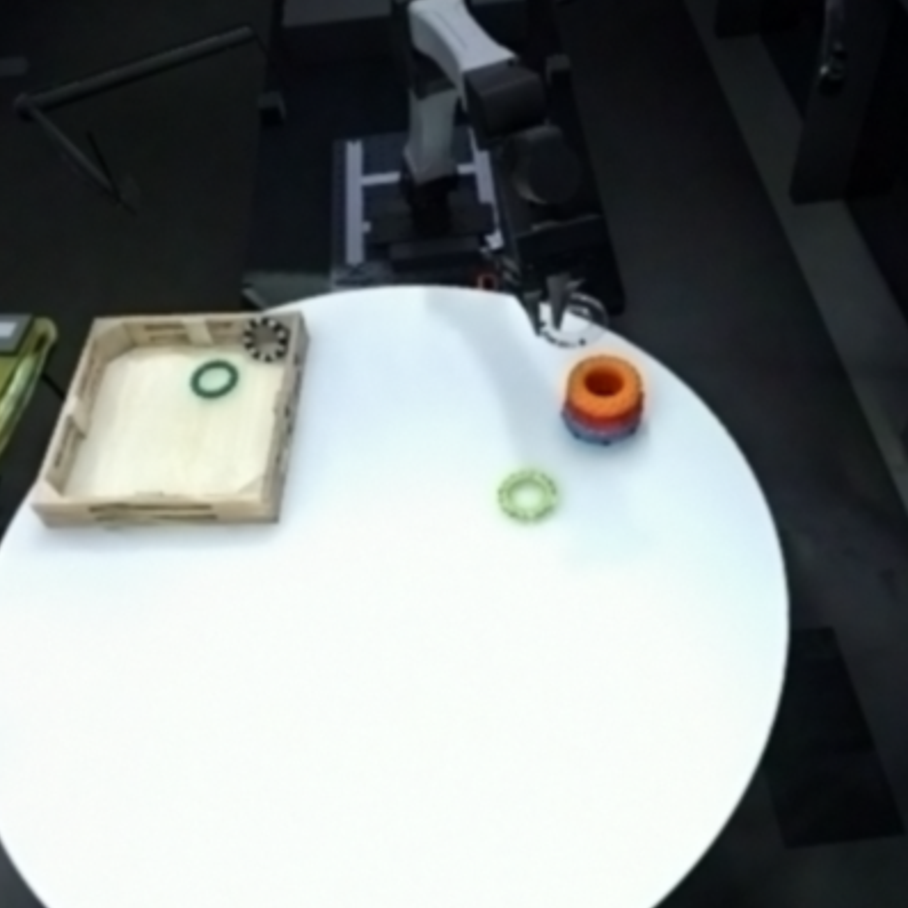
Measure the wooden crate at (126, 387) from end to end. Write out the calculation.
True span ~ 29.1 cm
Endpoints: (57, 422), (294, 417)
Span in the image = sqrt((294 - 57)**2 + (422 - 417)**2) = 237 px
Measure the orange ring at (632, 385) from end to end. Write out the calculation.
True span ~ 8.7 cm
Endpoints: (567, 385), (642, 385)
Span in the image = 642 - 567 = 75 px
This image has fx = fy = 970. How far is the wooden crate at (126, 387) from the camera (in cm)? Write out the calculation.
Distance from the camera = focal length * true span / span in the image = 970 * 29.1 / 237 = 119.1 cm
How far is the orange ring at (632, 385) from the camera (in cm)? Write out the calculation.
Distance from the camera = focal length * true span / span in the image = 970 * 8.7 / 75 = 112.5 cm
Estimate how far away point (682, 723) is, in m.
0.974
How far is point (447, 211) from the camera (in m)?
1.517
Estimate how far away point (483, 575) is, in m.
1.090
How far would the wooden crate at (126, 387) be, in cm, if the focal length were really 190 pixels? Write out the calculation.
Distance from the camera = focal length * true span / span in the image = 190 * 29.1 / 237 = 23.3 cm
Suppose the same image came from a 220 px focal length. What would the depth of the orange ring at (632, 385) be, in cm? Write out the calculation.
Distance from the camera = focal length * true span / span in the image = 220 * 8.7 / 75 = 25.5 cm
